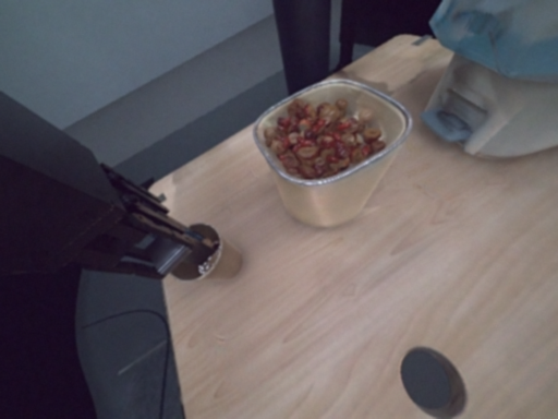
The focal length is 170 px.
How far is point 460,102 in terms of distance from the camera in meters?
0.25

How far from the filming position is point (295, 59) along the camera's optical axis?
1.667 feet

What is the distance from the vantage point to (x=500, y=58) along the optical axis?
176mm

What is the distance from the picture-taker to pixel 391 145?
0.475 ft

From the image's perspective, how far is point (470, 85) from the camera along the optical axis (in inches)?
8.85

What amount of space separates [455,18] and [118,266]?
1.398 ft

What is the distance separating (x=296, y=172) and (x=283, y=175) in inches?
0.65

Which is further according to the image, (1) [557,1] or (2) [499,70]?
(2) [499,70]

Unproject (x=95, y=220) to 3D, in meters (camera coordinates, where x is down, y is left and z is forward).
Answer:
(0.005, 0.086, 0.078)

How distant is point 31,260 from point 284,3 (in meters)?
0.65

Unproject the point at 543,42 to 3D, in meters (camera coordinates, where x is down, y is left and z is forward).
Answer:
(-0.147, -0.232, 0.147)

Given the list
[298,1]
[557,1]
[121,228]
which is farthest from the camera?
[298,1]

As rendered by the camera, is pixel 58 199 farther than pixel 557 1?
No

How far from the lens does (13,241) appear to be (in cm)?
6.3

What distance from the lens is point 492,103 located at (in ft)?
0.69

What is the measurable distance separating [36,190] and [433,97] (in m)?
0.46

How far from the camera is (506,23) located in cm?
16.7

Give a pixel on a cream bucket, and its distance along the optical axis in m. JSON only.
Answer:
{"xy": [306, 201], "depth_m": 0.183}
